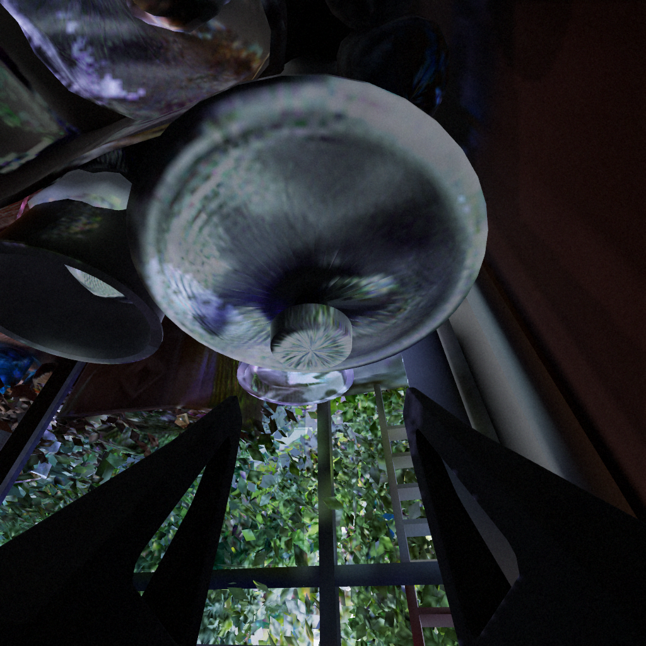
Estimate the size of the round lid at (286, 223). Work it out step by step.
Real size ≈ 16.6 cm
Edge pixels: (126, 223), (487, 223)
Apparent size = 487 - 126 = 361 px
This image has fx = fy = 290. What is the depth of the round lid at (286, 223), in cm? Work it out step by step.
Distance = focal length × real size / apparent size = 290 × 16.6 / 361 = 13.3 cm
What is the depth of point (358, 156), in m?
0.109
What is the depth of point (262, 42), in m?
0.199
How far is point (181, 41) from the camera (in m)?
0.181
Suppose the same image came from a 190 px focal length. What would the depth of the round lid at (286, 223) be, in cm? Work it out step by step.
Distance = focal length × real size / apparent size = 190 × 16.6 / 361 = 8.7 cm
